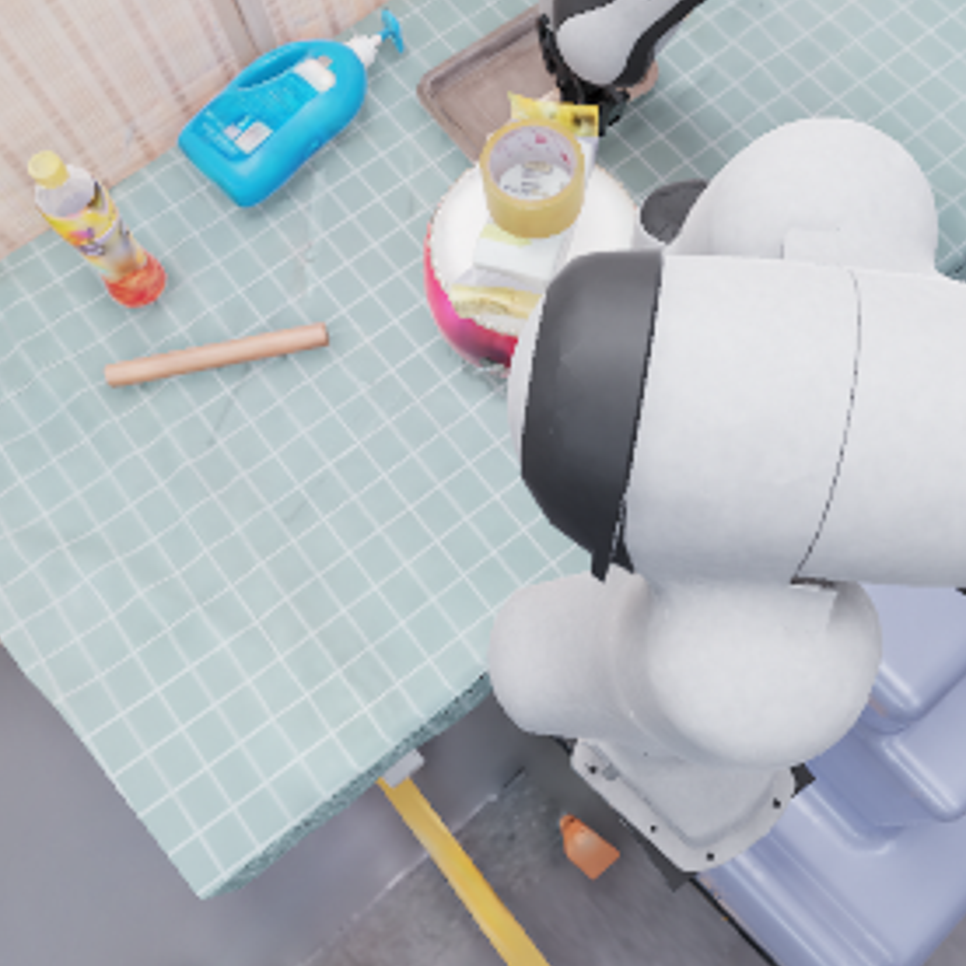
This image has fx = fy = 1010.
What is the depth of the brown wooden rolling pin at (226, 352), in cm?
109.0
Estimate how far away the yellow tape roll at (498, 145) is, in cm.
91.6
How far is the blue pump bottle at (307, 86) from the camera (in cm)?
122.0
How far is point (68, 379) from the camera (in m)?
1.11
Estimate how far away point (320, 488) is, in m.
1.08
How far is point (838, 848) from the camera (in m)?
1.34
